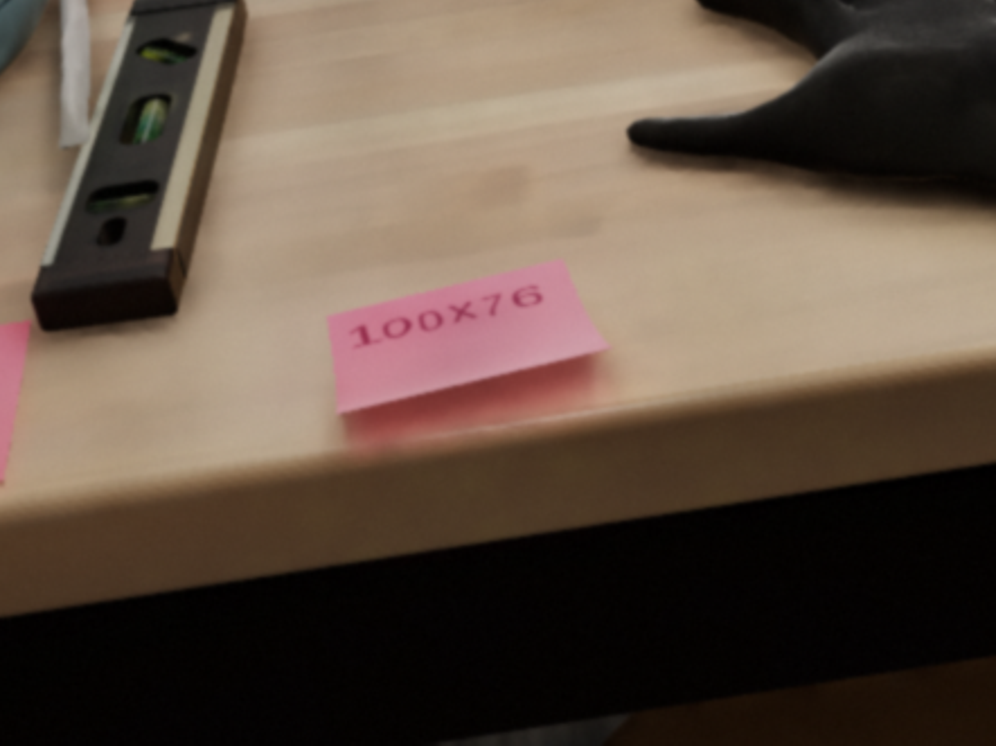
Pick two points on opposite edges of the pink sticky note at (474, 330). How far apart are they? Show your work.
Actual span ≈ 7.5 cm
Opposite edges: (333, 364), (583, 304)
Span in pixels = √((583 − 333)² + (364 − 304)²) = 257 px
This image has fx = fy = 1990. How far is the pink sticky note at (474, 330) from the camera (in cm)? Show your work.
Distance = focal length × actual span / span in pixels = 1990 × 7.5 / 257 = 58.1 cm
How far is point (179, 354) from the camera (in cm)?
59.3
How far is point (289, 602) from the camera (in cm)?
57.7
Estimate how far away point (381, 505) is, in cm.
55.1
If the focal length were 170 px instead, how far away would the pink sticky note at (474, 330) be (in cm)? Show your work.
Distance = focal length × actual span / span in pixels = 170 × 7.5 / 257 = 5.0 cm
